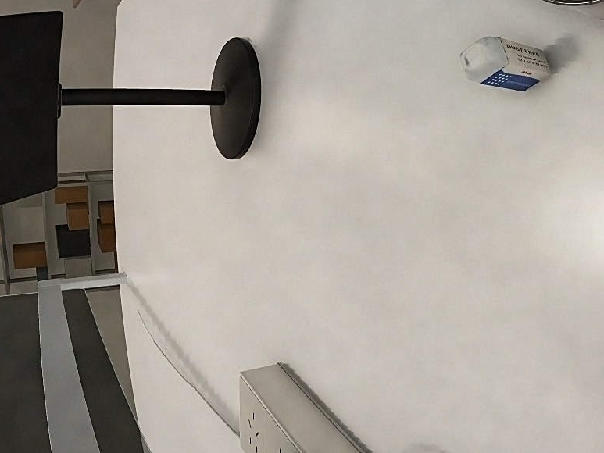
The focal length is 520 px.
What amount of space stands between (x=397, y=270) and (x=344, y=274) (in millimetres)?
54

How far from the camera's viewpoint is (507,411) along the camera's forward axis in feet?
0.689

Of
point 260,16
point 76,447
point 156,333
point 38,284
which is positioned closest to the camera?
point 260,16

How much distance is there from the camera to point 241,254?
0.470 meters

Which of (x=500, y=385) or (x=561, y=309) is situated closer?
(x=561, y=309)

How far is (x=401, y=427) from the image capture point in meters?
0.281

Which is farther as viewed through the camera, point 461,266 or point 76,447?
point 76,447

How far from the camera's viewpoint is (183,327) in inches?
27.40

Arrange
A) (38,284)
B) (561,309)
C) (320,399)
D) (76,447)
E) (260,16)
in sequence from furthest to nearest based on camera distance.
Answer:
(38,284) > (76,447) > (260,16) > (320,399) > (561,309)

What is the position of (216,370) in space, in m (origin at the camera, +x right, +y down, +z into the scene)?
(-0.102, 0.167, 0.583)

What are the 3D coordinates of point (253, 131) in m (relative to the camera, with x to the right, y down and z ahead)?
(-0.040, -0.078, 0.419)

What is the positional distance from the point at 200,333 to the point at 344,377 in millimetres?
330

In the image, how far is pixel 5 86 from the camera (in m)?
0.324

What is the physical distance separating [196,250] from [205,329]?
93 millimetres

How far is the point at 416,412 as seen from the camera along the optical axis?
26.8 centimetres

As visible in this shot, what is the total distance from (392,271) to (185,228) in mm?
407

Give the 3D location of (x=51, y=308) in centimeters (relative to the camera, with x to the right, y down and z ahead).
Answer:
(-46.9, 15.2, 88.2)

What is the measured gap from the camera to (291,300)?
0.390 m

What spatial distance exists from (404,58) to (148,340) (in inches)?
33.24

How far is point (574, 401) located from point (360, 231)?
159 mm

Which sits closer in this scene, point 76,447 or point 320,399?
point 320,399

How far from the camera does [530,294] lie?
0.642ft

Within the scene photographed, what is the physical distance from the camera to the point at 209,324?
582 millimetres
